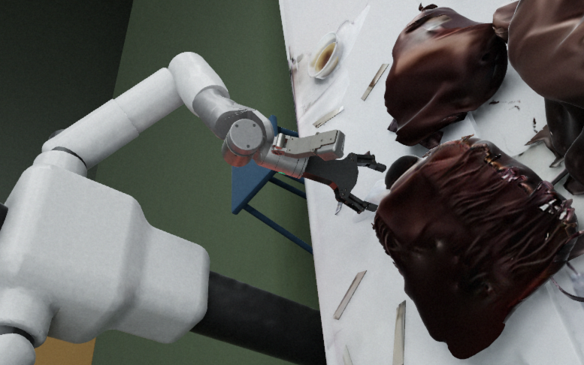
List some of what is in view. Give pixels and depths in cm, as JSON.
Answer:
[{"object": "white dish", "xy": [332, 37], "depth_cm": 160.8}, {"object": "brown fringed bag", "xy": [517, 232], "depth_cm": 79.0}]

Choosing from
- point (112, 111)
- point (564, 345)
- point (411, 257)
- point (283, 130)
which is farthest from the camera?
point (283, 130)

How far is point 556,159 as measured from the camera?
2.940 ft

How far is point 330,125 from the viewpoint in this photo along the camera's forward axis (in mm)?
1467

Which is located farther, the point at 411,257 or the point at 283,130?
the point at 283,130

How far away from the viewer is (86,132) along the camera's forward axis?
1254 millimetres

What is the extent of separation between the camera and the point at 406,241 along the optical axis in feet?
2.864

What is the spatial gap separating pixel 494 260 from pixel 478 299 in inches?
2.20

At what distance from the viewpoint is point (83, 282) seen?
1.034 meters

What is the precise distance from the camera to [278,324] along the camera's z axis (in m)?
1.292

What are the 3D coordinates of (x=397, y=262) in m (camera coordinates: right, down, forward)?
(0.149, 0.114, 0.883)

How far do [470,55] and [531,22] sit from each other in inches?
12.01

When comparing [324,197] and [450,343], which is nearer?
[450,343]

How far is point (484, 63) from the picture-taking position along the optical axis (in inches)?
40.00

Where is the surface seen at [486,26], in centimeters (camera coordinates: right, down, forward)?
(31.7, -25.3, 102.8)

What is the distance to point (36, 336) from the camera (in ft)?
3.271

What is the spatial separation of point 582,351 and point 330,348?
0.486m

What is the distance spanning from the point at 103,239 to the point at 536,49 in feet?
2.496
